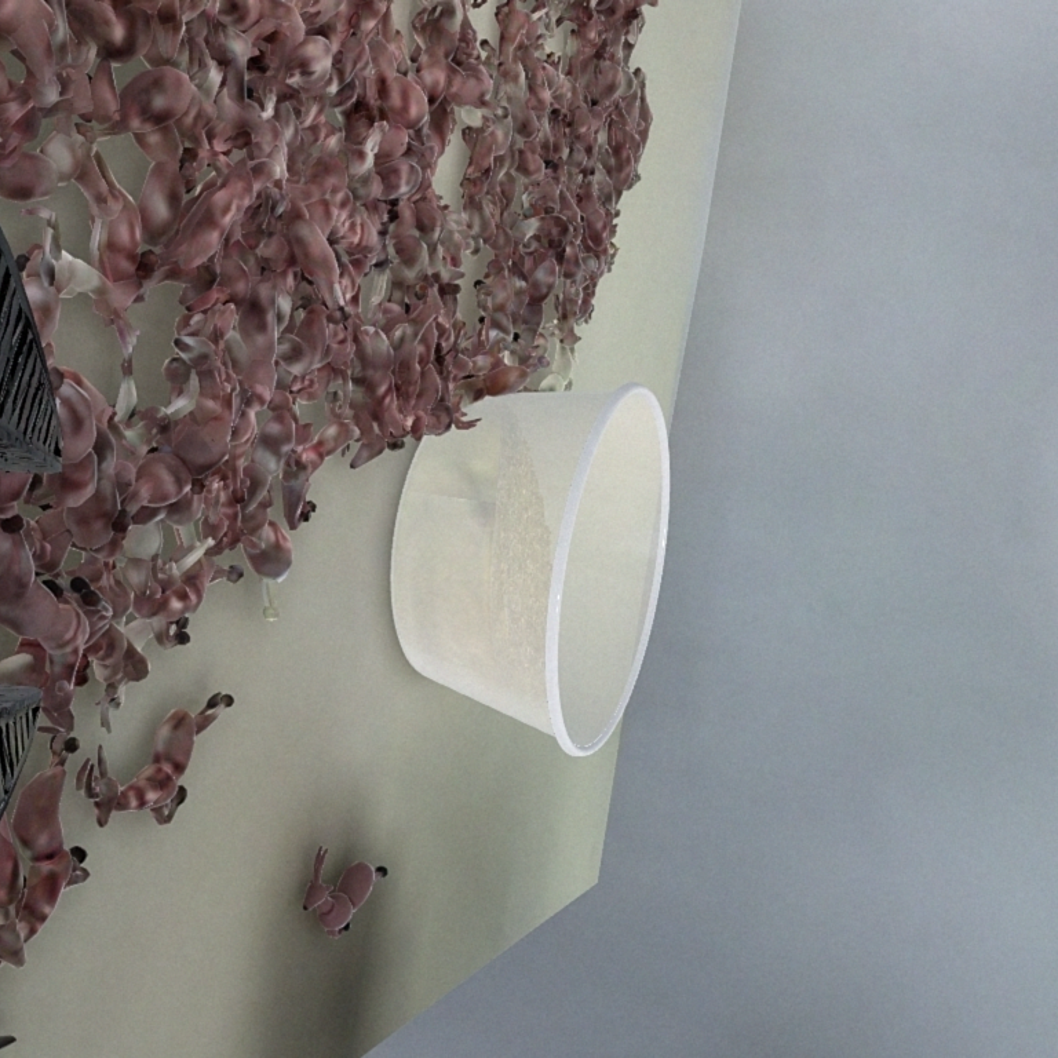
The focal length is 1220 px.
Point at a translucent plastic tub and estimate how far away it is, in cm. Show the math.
Pixel: (522, 608)
Endpoints: (505, 713), (551, 391)
Size in pixels = √((551 - 505)² + (713 - 391)²) = 325 px
True size ≈ 12.1 cm
Depth = focal length × true size / size in pixels = 1220 × 12.1 / 325 = 45.4 cm
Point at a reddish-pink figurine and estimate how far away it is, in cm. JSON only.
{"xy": [312, 334], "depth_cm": 35.0}
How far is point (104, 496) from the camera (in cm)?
27.5
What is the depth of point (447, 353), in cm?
44.7
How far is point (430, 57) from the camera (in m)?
0.404
